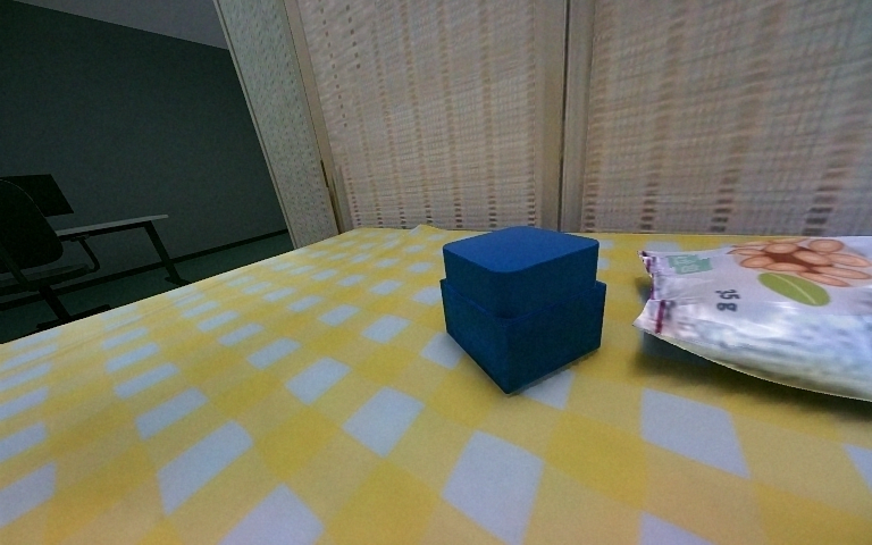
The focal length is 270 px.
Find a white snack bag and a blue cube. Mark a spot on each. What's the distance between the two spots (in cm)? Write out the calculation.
White snack bag: pixel (791, 305), depth ≈ 10.3 cm
Blue cube: pixel (508, 313), depth ≈ 11.3 cm
Difference across the image ≈ 10.5 cm
Depth difference = 11.3 - 10.3 = 1.0 cm
Total distance = √(difference across the image² + depth difference²) = √(10.5² + 1.0²) = 10.5 cm
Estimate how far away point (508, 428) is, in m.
0.11
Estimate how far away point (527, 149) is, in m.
0.40
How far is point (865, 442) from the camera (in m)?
0.09
